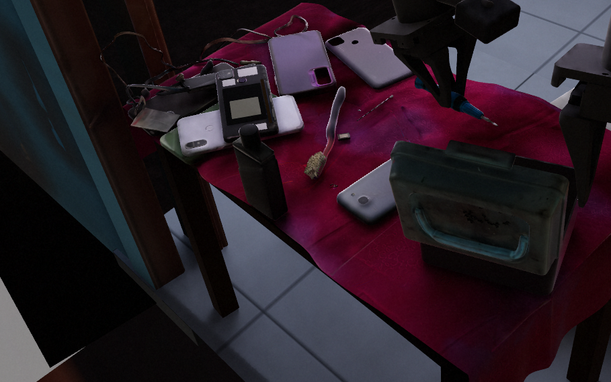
Input: If I'm looking through this camera, how far away is the toothbrush at pixel <331, 125>?
Output: It's 92.2 centimeters away.
Input: depth from camera for the black bottle at pixel <265, 190>
Output: 79.4 centimeters, roughly.
Input: Depth to the storage box at pixel <497, 212>, please.
Output: The camera is 57.9 centimeters from the storage box at pixel <497, 212>.
Input: Find the distance between the white phone at pixel <195, 134> and the camera.
Output: It's about 94.1 centimeters away.
